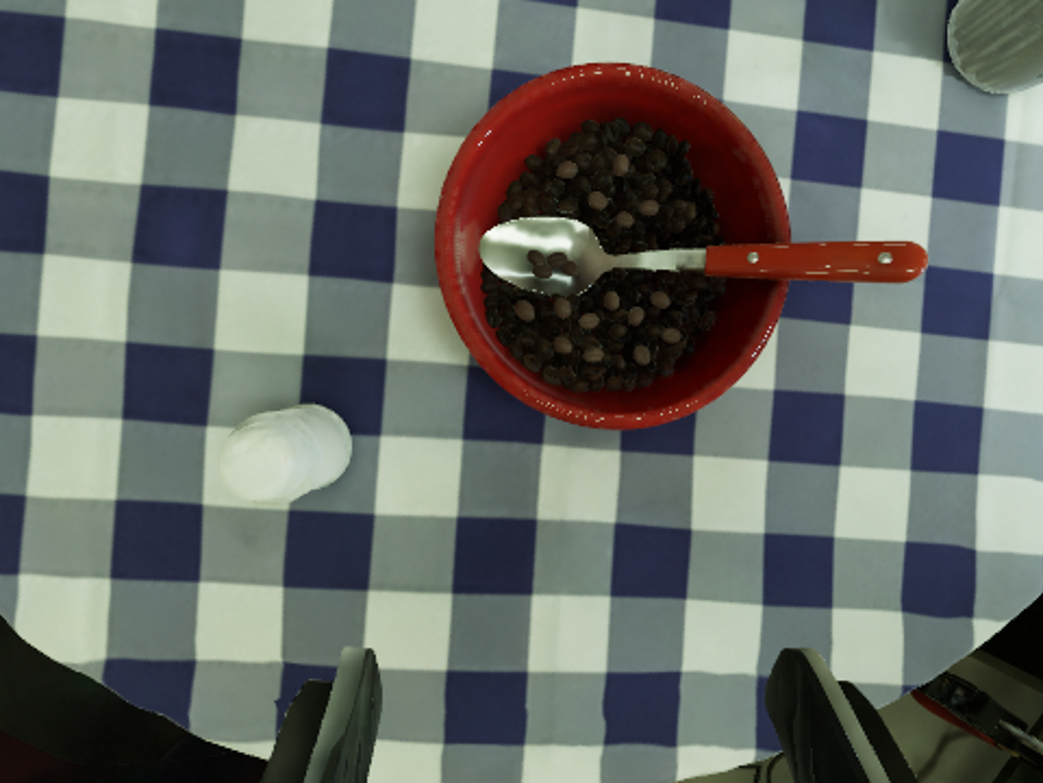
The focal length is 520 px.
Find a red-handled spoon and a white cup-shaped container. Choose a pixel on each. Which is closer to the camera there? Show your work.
Red-handled spoon: pixel (559, 235), depth ≈ 27.0 cm
White cup-shaped container: pixel (261, 446), depth ≈ 20.4 cm
Compare the depths: 20.4 < 27.0
Closer: white cup-shaped container
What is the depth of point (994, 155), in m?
0.31
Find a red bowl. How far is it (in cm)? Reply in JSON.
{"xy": [737, 325], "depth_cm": 25.3}
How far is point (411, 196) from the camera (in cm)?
28.0
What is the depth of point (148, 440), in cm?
26.9
